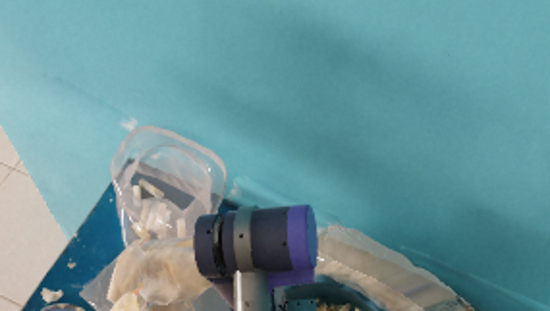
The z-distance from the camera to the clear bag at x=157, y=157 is 45 inches.
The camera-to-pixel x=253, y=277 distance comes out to 26 inches.
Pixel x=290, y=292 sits 41 inches from the camera.
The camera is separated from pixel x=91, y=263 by 45 inches.
